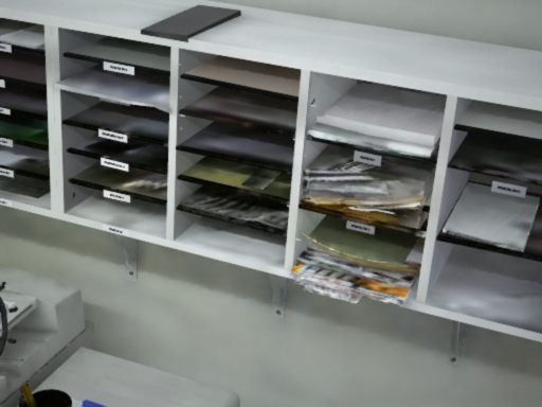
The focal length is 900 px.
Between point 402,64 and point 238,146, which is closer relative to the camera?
point 402,64

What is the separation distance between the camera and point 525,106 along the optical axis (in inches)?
54.46

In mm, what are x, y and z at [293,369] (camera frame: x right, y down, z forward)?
(54, 391, 2121)

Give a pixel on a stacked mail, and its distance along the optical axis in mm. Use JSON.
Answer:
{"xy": [391, 205], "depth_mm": 1508}

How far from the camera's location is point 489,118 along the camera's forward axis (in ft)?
4.922

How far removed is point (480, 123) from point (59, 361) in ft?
3.643

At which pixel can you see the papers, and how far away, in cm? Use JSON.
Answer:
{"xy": [319, 130], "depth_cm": 154.7}

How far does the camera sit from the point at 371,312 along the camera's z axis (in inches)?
78.13

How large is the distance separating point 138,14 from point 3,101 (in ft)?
1.137

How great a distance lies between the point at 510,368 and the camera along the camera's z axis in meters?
1.906

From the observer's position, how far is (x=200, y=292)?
2142mm

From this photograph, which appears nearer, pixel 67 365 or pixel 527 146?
pixel 527 146

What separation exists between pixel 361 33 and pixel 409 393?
83.4cm

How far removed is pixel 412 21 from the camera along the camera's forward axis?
1716 millimetres

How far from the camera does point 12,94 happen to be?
1857mm

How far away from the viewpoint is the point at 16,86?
6.265 ft

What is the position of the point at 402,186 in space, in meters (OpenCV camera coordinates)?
(0.223, -0.030, 1.521)

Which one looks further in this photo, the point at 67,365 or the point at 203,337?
the point at 203,337

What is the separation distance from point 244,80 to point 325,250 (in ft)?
1.116
